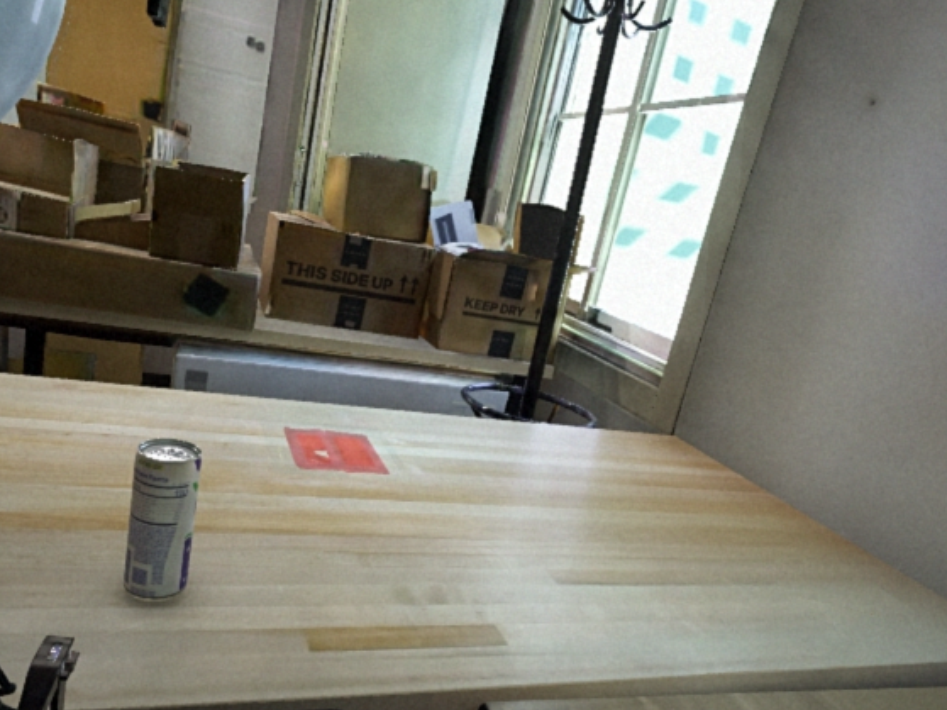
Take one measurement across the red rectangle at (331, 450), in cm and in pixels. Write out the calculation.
Actual span ≈ 19.1 cm
Endpoints: (268, 446), (398, 456)
Span in the image = √((398 − 268)² + (456 − 446)²) = 130 px
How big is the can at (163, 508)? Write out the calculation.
Actual span ≈ 14.0 cm
Endpoints: (154, 601), (170, 439)
Span in the image = √((170 − 154)² + (601 − 439)²) = 163 px
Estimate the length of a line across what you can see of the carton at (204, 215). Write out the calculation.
Actual span ≈ 20.0 cm
Endpoints: (152, 211), (245, 219)
Span in the image = √((245 − 152)² + (219 − 211)²) = 93 px
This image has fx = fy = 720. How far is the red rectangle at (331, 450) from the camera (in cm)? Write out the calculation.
Depth = focal length × actual span / span in the image = 720 × 19.1 / 130 = 105.8 cm
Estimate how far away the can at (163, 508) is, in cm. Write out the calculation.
Depth = focal length × actual span / span in the image = 720 × 14.0 / 163 = 61.8 cm
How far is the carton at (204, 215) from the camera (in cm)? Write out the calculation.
Depth = focal length × actual span / span in the image = 720 × 20.0 / 93 = 154.8 cm
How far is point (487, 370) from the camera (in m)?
1.986
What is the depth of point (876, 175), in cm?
116.8
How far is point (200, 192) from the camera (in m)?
1.603
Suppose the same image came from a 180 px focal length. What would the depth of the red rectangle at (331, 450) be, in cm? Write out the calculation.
Depth = focal length × actual span / span in the image = 180 × 19.1 / 130 = 26.4 cm
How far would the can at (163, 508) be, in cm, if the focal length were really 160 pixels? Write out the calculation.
Depth = focal length × actual span / span in the image = 160 × 14.0 / 163 = 13.7 cm
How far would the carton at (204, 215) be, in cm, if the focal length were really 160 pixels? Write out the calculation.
Depth = focal length × actual span / span in the image = 160 × 20.0 / 93 = 34.4 cm
